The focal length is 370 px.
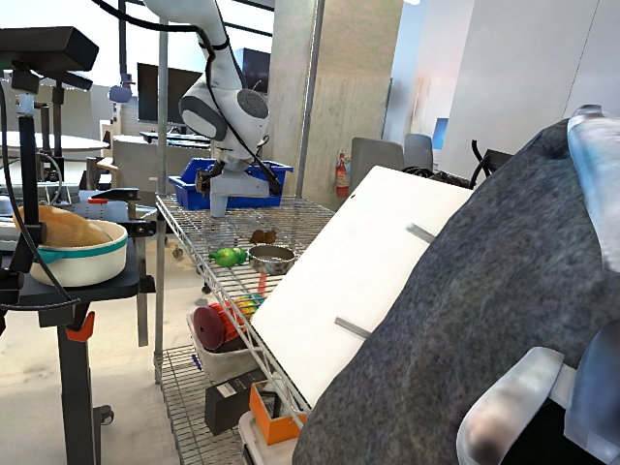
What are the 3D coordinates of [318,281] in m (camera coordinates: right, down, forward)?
(0.011, 0.065, 0.499)

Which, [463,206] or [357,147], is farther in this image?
[357,147]

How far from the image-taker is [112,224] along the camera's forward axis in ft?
1.932

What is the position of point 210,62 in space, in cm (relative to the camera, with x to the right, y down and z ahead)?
(-19.4, -33.2, 73.1)

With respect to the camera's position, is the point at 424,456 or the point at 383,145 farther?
the point at 383,145

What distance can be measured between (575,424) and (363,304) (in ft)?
0.809

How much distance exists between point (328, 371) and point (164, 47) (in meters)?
1.033

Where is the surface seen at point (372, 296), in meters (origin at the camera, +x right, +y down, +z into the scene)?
(0.071, 0.074, 0.428)

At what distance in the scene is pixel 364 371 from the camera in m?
0.348

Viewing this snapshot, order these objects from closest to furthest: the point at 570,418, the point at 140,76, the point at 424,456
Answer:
1. the point at 570,418
2. the point at 424,456
3. the point at 140,76

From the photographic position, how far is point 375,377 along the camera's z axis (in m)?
0.335

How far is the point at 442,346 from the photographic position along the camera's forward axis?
296mm

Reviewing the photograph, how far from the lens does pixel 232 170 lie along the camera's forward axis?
0.871 metres

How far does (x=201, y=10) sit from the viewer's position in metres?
0.632

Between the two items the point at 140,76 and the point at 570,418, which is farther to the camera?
the point at 140,76

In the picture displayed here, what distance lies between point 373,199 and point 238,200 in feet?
2.287

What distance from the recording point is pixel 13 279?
43.3 cm

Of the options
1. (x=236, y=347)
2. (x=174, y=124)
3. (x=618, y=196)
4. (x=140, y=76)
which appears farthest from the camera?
(x=174, y=124)

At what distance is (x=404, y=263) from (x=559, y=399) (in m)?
0.228

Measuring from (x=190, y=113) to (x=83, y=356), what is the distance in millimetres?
535

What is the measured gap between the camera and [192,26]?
674mm

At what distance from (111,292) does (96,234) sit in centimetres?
8.6

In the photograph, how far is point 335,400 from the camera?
354mm
